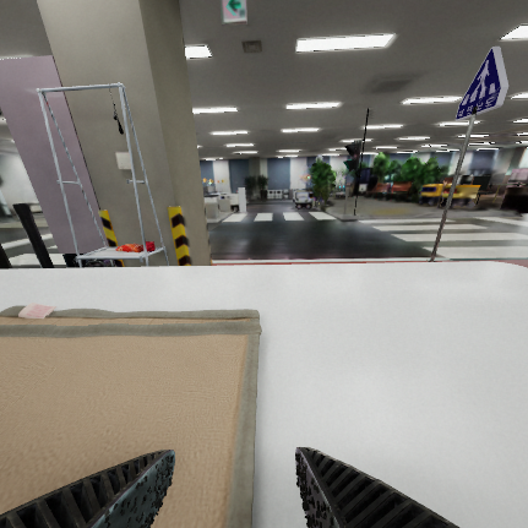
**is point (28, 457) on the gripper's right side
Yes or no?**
no

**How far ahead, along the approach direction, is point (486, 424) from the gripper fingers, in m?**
0.059 m

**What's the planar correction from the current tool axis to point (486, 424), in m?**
0.154 m right / 0.020 m down

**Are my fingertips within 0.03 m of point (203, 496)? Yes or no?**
no

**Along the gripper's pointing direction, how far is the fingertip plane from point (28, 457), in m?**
0.040 m

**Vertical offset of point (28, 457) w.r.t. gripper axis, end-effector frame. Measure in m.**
0.027 m down

